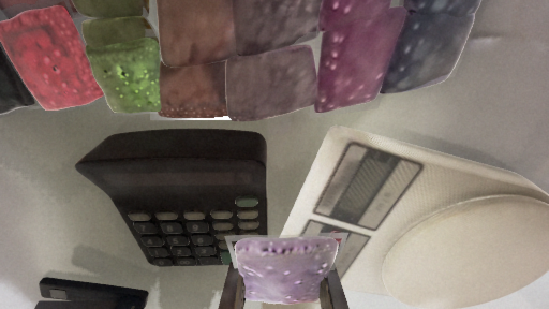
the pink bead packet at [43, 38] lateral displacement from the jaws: Left 127mm.
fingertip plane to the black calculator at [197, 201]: 71mm.
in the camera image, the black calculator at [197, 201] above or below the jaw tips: Above.
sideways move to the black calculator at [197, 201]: Left 61mm.
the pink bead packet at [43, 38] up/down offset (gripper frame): Up 95mm.
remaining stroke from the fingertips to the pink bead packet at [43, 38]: 72mm.
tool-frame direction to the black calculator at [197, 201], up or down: Down.
